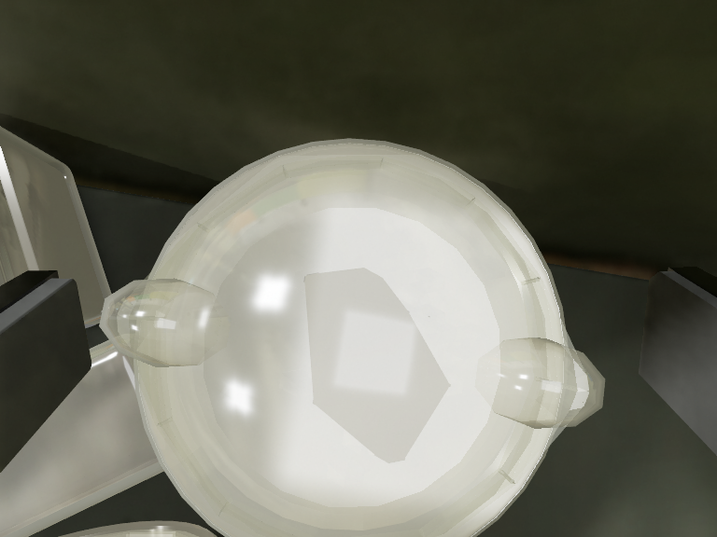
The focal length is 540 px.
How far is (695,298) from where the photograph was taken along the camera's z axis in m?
0.066

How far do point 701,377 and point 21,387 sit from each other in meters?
0.080

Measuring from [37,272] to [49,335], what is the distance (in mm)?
11

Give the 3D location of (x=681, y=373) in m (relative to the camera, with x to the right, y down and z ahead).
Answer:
(0.041, 0.013, 0.069)

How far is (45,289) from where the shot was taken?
0.070 metres

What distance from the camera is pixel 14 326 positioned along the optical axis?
60mm

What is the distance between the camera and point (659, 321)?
74mm

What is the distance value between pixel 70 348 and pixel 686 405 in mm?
80

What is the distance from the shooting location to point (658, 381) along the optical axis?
7.4 cm

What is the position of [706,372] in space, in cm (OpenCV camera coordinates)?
(4.1, 1.2, 6.4)

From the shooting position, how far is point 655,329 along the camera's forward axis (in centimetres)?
7.5

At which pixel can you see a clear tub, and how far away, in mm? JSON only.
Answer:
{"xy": [168, 271], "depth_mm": 71}

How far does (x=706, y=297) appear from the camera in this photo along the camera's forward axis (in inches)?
2.56

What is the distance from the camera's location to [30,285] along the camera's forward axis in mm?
70
